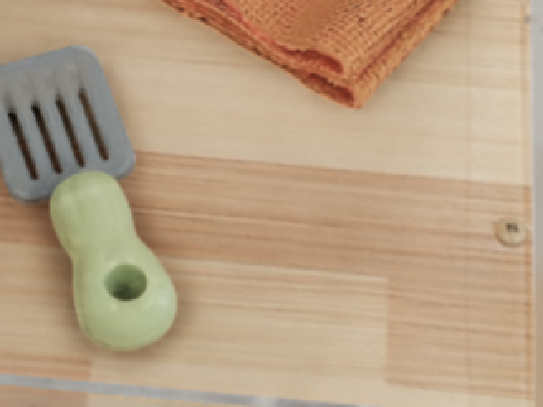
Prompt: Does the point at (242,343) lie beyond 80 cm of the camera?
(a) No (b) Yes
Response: a

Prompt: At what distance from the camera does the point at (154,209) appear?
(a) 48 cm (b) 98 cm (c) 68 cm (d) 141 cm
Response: a

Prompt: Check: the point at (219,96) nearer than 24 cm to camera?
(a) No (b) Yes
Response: a

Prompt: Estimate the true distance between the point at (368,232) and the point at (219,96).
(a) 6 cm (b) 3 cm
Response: a

